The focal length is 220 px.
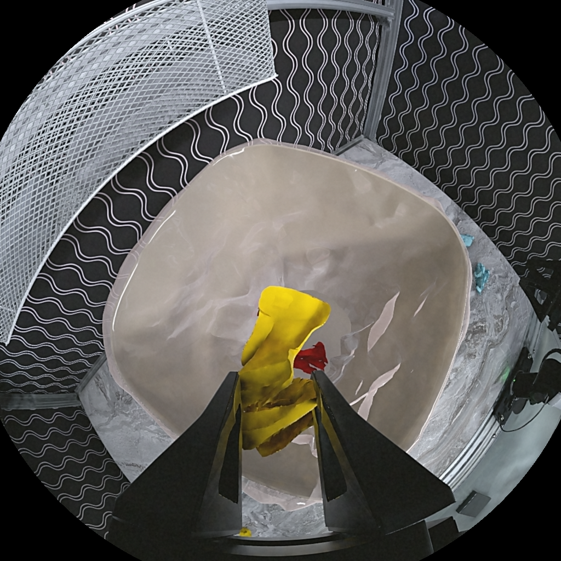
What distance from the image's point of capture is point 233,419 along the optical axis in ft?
0.214

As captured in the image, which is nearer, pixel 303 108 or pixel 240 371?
pixel 240 371

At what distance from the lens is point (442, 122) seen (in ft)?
1.038

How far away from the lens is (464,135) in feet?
0.953

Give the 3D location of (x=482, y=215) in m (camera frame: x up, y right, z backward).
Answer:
(0.184, 0.566, -0.395)

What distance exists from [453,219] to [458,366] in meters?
0.342

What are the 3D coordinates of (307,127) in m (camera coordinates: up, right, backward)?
(0.334, 0.059, -0.385)

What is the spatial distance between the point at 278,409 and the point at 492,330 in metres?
0.531

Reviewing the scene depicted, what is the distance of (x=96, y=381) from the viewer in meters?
0.352

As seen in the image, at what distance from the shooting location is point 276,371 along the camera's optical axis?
0.274ft

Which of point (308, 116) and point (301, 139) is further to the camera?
point (301, 139)

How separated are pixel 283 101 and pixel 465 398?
67.7 centimetres

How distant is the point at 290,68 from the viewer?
0.239 metres

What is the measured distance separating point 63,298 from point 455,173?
91.9cm

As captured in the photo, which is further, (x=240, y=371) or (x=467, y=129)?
(x=467, y=129)

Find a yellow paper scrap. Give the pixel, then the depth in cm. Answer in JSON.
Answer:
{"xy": [274, 405], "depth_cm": 8.9}

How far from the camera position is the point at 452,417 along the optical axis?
270 millimetres

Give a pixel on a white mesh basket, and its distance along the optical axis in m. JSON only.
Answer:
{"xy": [66, 188], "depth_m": 0.116}

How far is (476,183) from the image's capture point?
1.153 ft
